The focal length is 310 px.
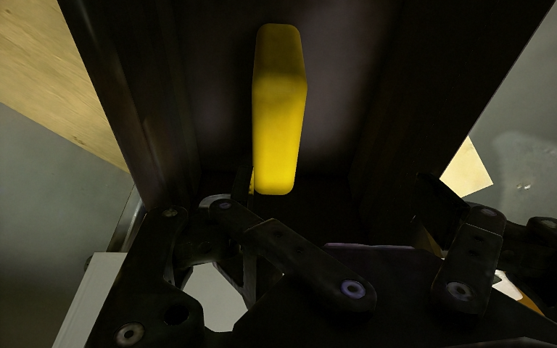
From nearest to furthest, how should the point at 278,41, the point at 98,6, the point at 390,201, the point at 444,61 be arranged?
the point at 98,6 → the point at 444,61 → the point at 278,41 → the point at 390,201

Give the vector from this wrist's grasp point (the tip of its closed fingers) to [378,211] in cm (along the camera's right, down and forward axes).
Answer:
(13.5, 6.0, 33.1)

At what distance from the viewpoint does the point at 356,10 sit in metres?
0.409

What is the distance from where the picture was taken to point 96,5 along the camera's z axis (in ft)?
0.792

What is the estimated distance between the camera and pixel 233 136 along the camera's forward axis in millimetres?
564

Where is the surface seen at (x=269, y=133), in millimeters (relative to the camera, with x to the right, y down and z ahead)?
(-10, -47, 354)

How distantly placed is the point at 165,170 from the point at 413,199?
358 millimetres

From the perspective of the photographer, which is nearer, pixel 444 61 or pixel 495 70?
pixel 495 70

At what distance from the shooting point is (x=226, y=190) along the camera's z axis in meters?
0.603

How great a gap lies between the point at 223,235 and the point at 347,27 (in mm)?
403

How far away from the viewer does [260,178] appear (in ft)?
1.351

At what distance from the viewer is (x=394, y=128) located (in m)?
0.437

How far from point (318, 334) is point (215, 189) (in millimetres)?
551

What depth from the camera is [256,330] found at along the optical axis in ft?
0.226

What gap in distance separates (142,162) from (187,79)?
0.191m

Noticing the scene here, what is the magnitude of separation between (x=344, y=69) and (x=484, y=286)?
0.441 m

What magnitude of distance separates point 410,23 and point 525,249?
358mm

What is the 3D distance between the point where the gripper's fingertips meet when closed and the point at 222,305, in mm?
170

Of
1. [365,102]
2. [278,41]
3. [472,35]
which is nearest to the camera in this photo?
[472,35]

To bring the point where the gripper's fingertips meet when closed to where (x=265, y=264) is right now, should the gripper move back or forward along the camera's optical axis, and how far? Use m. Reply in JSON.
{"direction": "back", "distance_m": 0.075}

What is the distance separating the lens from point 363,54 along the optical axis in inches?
17.85

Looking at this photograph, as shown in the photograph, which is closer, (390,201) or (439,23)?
(439,23)

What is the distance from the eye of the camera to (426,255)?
9.6 cm

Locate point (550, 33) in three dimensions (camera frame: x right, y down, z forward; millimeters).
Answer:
(1219, -630, 1375)

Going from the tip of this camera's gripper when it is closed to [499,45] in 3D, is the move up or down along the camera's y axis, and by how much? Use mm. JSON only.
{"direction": "up", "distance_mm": 105}

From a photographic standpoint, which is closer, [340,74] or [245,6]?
[245,6]

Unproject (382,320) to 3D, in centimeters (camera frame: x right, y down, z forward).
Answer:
(2.4, 3.5, 7.2)
